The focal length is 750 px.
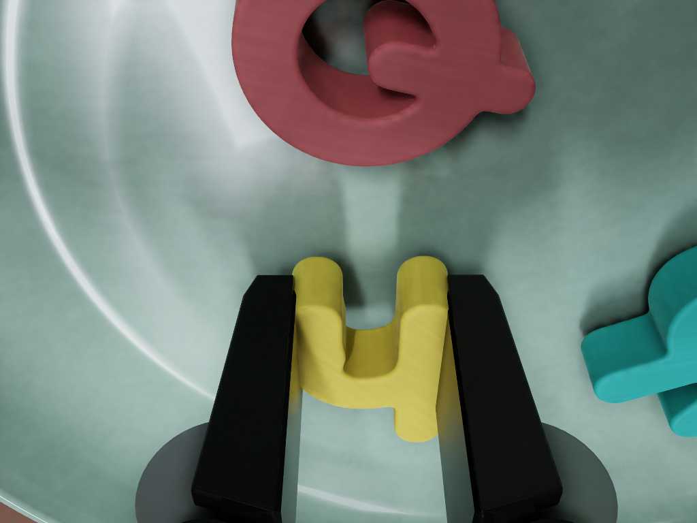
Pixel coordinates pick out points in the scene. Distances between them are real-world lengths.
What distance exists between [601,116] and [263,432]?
0.06m

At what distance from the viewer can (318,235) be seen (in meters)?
0.12

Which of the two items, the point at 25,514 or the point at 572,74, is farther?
the point at 25,514

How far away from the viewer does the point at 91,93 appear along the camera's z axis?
9.8cm

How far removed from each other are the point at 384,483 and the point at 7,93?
104 mm

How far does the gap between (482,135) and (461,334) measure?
29 mm

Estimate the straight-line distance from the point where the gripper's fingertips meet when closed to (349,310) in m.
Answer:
0.01

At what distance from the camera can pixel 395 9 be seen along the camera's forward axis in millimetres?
89

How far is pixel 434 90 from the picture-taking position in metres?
0.09

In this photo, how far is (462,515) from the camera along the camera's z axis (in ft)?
0.30

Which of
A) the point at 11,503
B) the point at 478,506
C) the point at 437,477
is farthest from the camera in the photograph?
the point at 437,477

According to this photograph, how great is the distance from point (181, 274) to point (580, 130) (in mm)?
65

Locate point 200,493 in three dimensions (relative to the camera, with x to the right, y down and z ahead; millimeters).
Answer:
(-17, 26, 83)

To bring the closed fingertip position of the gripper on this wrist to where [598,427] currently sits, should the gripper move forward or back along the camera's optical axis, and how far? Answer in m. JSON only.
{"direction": "forward", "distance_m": 0.033}

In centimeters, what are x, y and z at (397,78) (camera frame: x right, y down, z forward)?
(0.6, -2.1, 8.7)

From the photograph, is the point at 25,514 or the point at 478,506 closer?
the point at 478,506

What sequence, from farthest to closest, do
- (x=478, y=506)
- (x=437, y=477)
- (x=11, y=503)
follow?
1. (x=437, y=477)
2. (x=11, y=503)
3. (x=478, y=506)

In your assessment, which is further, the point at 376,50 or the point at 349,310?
the point at 349,310

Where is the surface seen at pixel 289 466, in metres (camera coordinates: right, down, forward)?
(-0.007, 0.026, 0.094)

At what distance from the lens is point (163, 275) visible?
121mm

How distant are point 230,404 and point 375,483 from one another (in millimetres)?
73

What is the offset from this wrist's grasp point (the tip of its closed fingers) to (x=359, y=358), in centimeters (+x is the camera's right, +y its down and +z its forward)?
(-0.1, 0.5, 0.1)

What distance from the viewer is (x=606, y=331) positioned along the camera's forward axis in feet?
0.42

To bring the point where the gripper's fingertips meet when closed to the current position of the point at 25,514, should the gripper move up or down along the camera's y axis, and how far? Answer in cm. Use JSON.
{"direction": "down", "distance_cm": 3.2}

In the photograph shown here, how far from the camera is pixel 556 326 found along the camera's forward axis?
0.438 ft

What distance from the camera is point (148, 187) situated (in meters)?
0.11

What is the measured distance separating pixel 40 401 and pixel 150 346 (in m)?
0.02
